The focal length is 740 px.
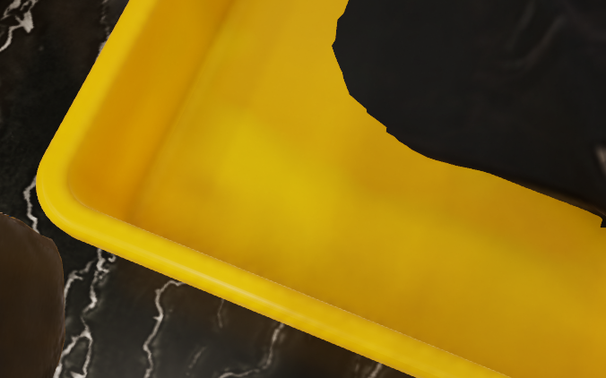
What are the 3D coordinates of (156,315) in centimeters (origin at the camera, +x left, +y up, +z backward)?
(5.5, -4.7, -27.9)

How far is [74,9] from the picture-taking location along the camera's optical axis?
317 millimetres

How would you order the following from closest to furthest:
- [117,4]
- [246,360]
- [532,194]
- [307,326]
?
[307,326] < [246,360] < [532,194] < [117,4]

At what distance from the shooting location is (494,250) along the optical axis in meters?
0.289

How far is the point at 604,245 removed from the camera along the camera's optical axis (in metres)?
0.291

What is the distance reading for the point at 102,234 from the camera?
22.2 cm

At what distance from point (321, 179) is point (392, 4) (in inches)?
3.38

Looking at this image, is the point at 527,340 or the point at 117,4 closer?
the point at 527,340

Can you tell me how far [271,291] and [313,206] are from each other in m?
0.077

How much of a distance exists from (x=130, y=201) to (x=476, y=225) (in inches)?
5.28

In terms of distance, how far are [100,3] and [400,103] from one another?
0.448 feet

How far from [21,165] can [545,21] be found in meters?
0.214

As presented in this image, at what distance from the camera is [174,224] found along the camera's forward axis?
287 millimetres

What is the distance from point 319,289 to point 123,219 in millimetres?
79

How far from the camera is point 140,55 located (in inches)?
9.89

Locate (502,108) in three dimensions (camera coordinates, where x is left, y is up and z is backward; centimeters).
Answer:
(-7.9, 3.2, -29.5)

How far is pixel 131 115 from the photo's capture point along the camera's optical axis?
0.260 meters

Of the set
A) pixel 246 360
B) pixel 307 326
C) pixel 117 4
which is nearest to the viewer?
pixel 307 326

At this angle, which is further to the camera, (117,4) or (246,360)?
(117,4)

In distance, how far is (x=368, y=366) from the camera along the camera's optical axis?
0.276 m

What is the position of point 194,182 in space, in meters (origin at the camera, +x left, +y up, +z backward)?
(0.043, 0.003, -0.293)

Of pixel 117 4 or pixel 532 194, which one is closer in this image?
pixel 532 194

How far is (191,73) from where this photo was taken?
0.982ft
